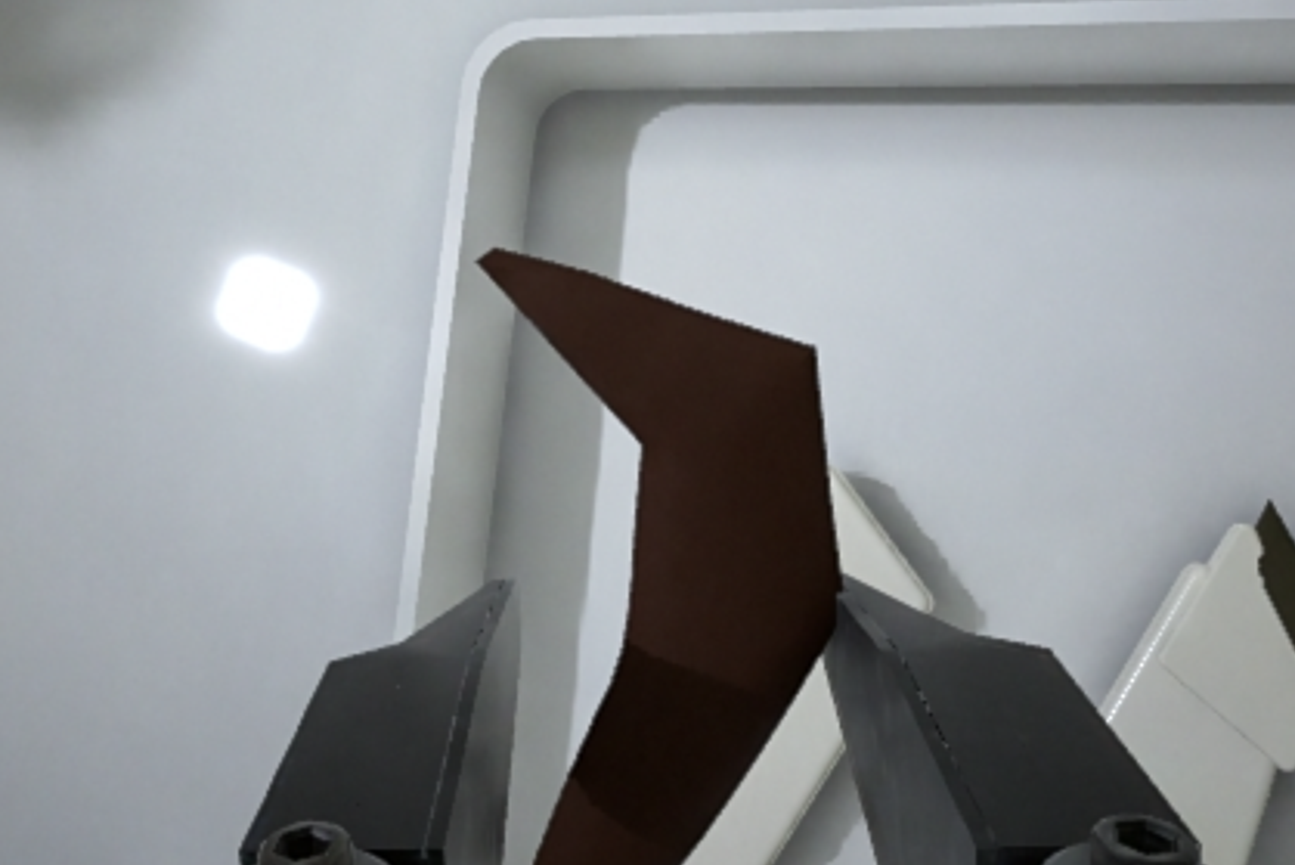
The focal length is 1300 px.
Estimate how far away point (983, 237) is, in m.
0.292
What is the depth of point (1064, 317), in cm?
28.4
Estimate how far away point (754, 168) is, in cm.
31.5
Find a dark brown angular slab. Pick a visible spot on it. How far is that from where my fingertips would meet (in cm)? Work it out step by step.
Where the fingertips would meet: pixel (666, 601), depth ≈ 13.6 cm
Dark brown angular slab: pixel (745, 503), depth ≈ 11.7 cm
Ahead = object depth − fingertip depth = 11.7 − 13.6 = -1.9 cm
Right of the fingertips ≈ 0.5 cm
Down from the fingertips ≈ -1.2 cm
Straight-line distance = √(ahead² + right² + down²) = √((-1.9)² + 0.5² + (-1.2)²) = 2.3 cm
